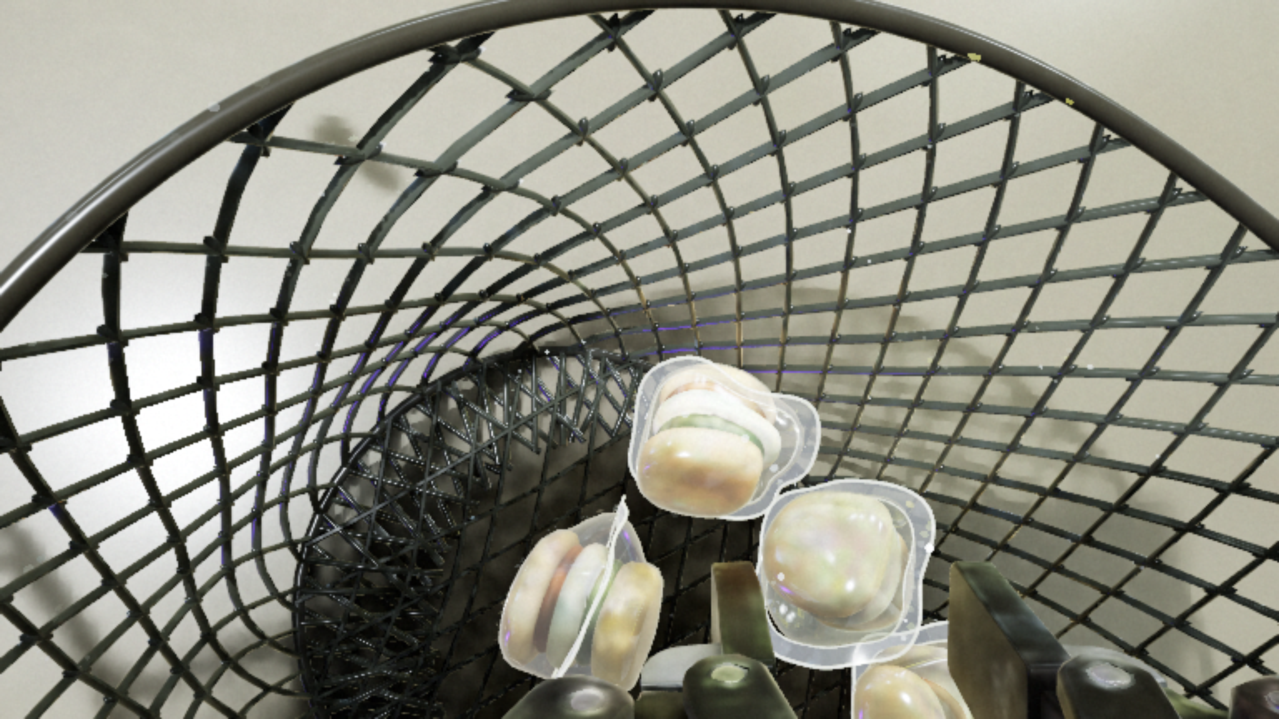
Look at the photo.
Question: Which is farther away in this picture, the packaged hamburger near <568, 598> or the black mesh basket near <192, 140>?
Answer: The packaged hamburger.

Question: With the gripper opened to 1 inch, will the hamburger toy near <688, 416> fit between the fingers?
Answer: Nope.

